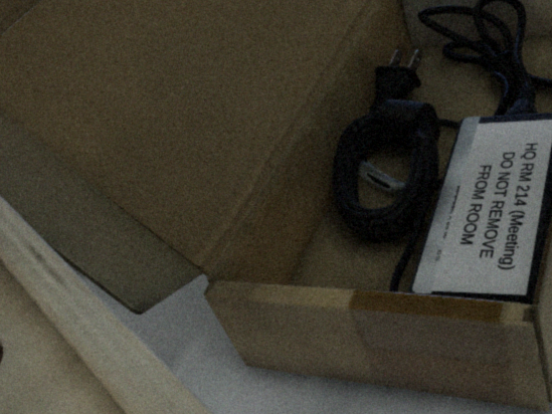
Relative to the camera, is the black power adapter cable located at [419, 128] nearer than the point at [5, 296]? Yes or no? -> no
For this image, determine the depth of the point at [506, 333]. Measure in centimeters. Answer in a sentence. -> The scene depth at the point at [506, 333] is 24.1 cm.
Report the depth value at the point at [453, 244]. Measure in centimeters. Answer in a sentence. -> Relative to the camera, the point at [453, 244] sits at a depth of 28.8 cm.
closer to camera: the point at [14, 359] or the point at [413, 107]? Answer in a sentence. -> In this photo, of the point at [14, 359] and the point at [413, 107], the one closer to the camera is the point at [14, 359].
Let me know the depth of the point at [281, 11]. Measure in centimeters. Answer in a sentence. -> By my estimate, the point at [281, 11] is 38.8 cm from the camera.
Please report the distance between the lens and the point at [88, 78]. Measure in centimeters. Answer in a sentence. -> The camera sees the point at [88, 78] at a depth of 31.0 cm.
I need the actual distance from the point at [14, 359] to the black power adapter cable located at [419, 128], not the on-screen one. Measure in centimeters. Answer in a sentence. -> From the point at [14, 359] to the black power adapter cable located at [419, 128] it is 24.7 cm.
